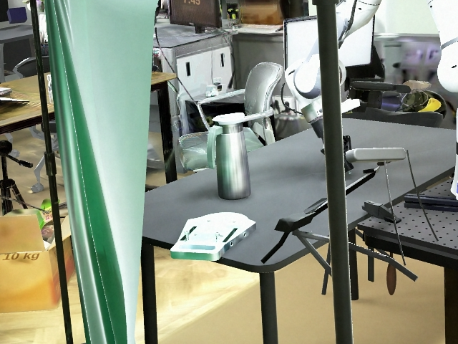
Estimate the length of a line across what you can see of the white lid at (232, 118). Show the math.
Real size ≈ 8.8 cm
Edges: (214, 121), (244, 117)
Apparent size = √((244 − 214)² + (121 − 117)²) = 30 px
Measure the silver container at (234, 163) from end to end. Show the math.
Real size ≈ 21.9 cm
Edges: (222, 124), (233, 199)
Apparent size = √((233 − 222)² + (199 − 124)²) = 76 px
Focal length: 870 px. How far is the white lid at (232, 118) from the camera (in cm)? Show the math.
Depth = focal length × real size / apparent size = 870 × 8.8 / 30 = 255.2 cm
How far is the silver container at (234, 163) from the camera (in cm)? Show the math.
Depth = focal length × real size / apparent size = 870 × 21.9 / 76 = 250.7 cm
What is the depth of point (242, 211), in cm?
238.3
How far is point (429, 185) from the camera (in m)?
2.511
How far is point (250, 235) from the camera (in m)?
2.199
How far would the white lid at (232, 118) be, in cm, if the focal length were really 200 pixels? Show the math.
Depth = focal length × real size / apparent size = 200 × 8.8 / 30 = 58.7 cm
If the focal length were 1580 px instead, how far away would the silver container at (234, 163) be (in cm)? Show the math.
Depth = focal length × real size / apparent size = 1580 × 21.9 / 76 = 455.3 cm
